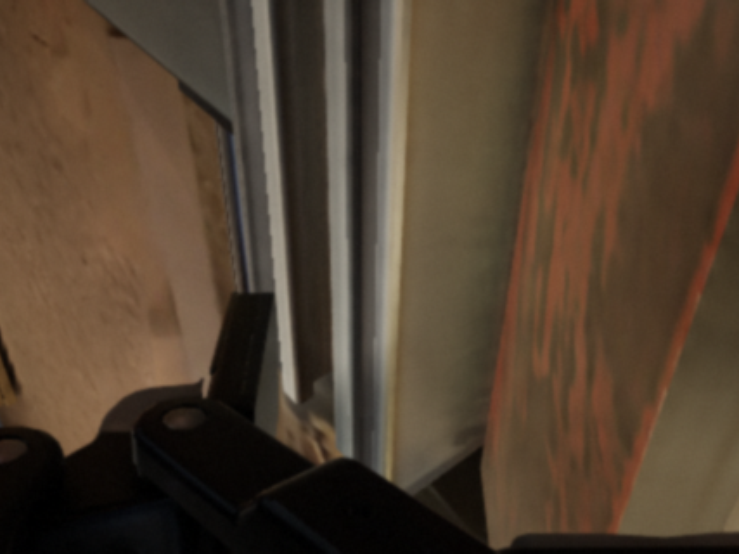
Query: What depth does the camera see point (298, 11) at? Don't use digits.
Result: Twenty-three centimetres.
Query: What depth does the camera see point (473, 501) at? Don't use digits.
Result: Forty-one centimetres.
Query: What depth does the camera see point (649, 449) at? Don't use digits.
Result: Fourteen centimetres.
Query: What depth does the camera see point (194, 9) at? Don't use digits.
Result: Forty-one centimetres.
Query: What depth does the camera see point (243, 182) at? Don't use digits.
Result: Twenty-nine centimetres.
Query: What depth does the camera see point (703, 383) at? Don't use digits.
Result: Thirteen centimetres.
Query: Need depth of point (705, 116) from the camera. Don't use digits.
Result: Eleven centimetres.
